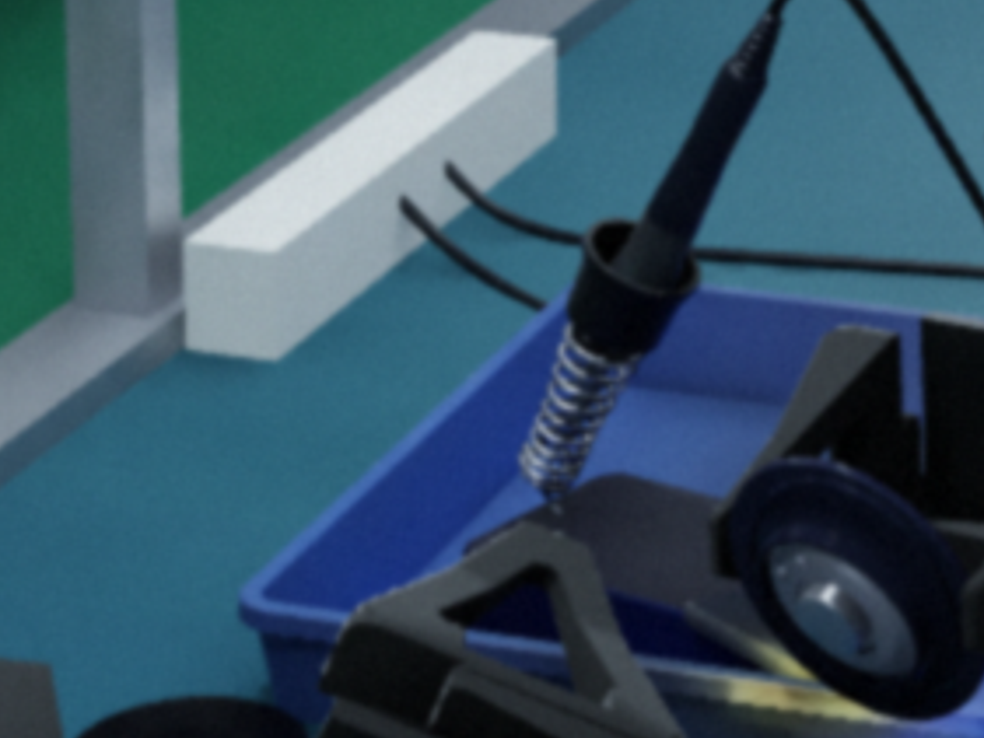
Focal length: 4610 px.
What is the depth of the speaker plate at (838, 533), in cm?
103.8
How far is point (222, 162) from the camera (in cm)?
192.3
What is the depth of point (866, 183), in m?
1.889
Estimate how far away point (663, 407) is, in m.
1.632
